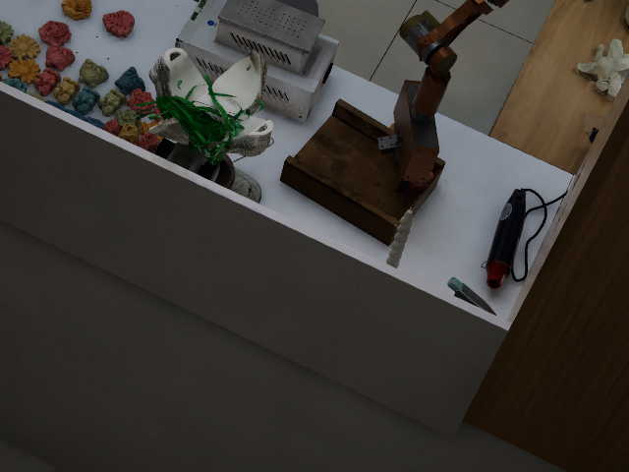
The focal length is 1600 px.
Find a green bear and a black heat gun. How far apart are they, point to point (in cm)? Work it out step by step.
Green bear: at (112, 102), depth ≈ 280.9 cm
Black heat gun: at (501, 260), depth ≈ 271.9 cm
Offset in the image plane ≈ 72.7 cm
Depth offset = 280.9 - 271.9 = 9.0 cm
Total distance = sqrt(offset in the image plane^2 + depth offset^2) = sqrt(72.7^2 + 9.0^2) = 73.3 cm
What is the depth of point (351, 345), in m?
2.556
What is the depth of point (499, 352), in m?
2.414
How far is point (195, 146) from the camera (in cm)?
244.9
